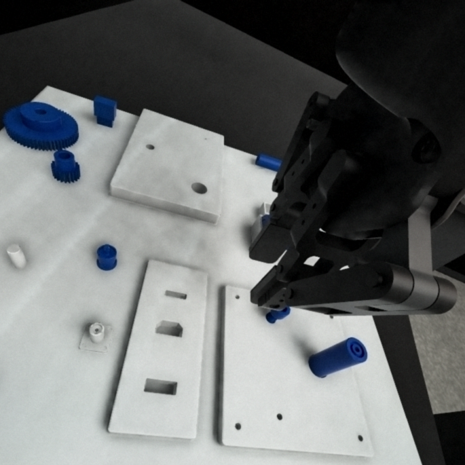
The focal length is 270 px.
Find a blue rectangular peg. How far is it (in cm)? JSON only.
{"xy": [104, 106], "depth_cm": 28.5}
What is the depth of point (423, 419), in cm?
22.4
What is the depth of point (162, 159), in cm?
28.1
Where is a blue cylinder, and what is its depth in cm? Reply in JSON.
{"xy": [272, 165], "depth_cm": 35.2}
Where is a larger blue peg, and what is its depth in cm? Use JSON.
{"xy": [328, 362], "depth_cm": 18.6}
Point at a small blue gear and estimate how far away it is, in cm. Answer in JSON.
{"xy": [59, 169], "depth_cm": 23.2}
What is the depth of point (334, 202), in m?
0.11
